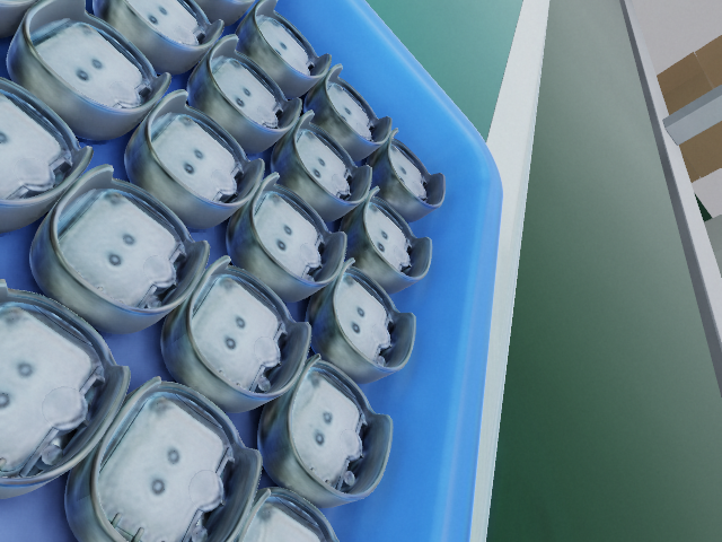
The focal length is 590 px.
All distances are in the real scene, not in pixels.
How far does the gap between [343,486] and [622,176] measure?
0.631 meters

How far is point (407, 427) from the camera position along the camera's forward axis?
12.8 centimetres

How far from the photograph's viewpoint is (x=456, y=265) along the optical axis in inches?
6.40

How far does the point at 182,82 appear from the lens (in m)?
0.141

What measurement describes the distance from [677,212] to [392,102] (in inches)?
28.02

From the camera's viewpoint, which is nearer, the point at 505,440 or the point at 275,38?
the point at 275,38

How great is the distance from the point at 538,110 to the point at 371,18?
397 millimetres

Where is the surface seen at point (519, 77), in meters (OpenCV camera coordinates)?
(0.129, -0.158, 0.483)

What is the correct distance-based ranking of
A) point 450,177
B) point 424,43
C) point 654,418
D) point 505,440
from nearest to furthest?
point 450,177 → point 505,440 → point 424,43 → point 654,418

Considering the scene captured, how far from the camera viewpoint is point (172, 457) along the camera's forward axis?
9.4cm

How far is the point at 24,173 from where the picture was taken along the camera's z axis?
3.83 inches

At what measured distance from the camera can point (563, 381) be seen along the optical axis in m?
0.321

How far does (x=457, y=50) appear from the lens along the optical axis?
1.327ft

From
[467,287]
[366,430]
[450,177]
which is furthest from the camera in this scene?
[450,177]

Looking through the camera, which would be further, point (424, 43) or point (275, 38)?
point (424, 43)

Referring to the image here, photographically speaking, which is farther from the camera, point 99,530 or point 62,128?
point 62,128

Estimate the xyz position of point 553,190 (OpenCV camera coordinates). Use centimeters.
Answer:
(14.9, -6.3, 46.0)

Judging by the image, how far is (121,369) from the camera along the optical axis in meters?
0.089

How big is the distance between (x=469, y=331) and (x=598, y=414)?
230mm

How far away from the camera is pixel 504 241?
314 millimetres

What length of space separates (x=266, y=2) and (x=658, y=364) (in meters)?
0.407

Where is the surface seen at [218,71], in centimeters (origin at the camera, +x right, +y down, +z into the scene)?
(-3.5, -4.8, 14.4)

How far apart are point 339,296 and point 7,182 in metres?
0.071
